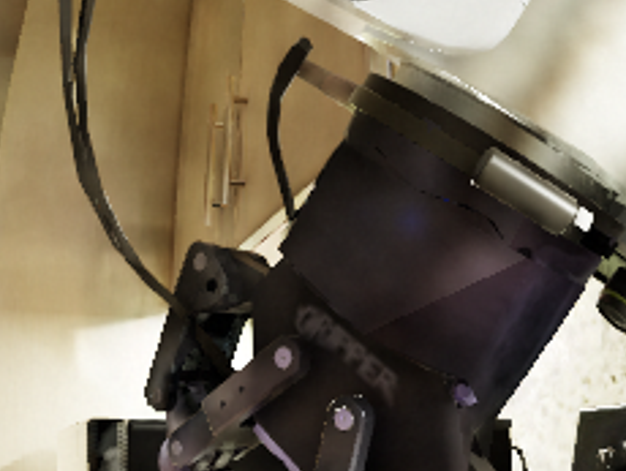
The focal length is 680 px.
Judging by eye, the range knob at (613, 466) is 48.8 cm from the camera.
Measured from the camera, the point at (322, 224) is 15.3 cm away.
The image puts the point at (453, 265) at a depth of 13.7 cm.
